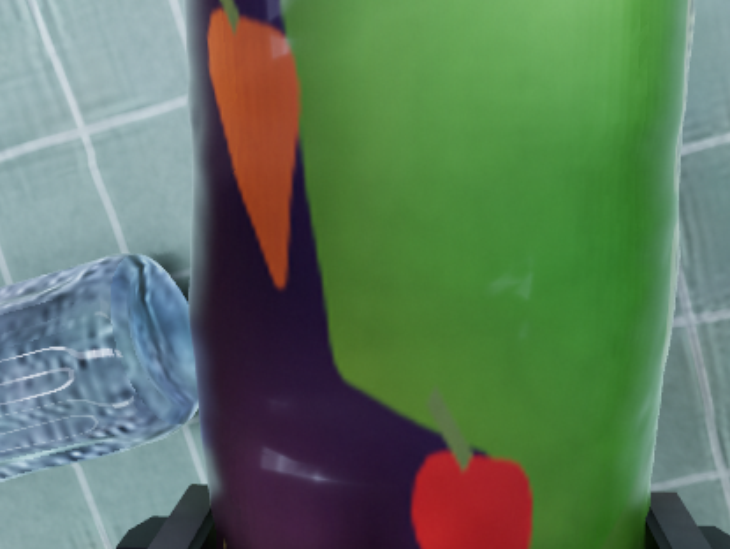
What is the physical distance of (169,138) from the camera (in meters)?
0.284

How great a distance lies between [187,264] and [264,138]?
0.190 meters

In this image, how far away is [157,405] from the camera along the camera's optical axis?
0.851ft

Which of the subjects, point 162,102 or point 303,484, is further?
point 162,102

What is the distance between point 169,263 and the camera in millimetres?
295

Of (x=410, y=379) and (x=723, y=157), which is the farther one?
(x=723, y=157)

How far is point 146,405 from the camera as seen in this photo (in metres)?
0.256

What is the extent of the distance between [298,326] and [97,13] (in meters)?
0.192

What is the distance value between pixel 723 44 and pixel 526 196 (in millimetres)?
172

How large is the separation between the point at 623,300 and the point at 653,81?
2.5 centimetres

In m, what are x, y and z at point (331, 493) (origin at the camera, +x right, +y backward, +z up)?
(-0.004, -0.116, -0.025)

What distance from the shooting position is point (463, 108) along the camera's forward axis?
0.101 meters

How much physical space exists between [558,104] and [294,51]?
0.028m

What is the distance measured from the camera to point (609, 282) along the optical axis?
0.113 meters

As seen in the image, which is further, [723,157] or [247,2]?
[723,157]

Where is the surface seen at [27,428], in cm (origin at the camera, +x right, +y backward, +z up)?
(-8.6, -26.1, -3.9)

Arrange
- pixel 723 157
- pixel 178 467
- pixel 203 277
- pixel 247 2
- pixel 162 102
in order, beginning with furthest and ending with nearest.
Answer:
pixel 178 467
pixel 162 102
pixel 723 157
pixel 203 277
pixel 247 2

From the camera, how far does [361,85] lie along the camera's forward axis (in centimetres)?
10.1

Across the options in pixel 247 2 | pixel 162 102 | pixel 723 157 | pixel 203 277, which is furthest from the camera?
pixel 162 102

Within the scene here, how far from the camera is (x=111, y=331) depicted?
0.251m

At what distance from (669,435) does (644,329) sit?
0.574ft

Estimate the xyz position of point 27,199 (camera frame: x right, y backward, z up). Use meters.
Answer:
(-0.099, -0.297, 0.022)

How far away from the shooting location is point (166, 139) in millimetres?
284
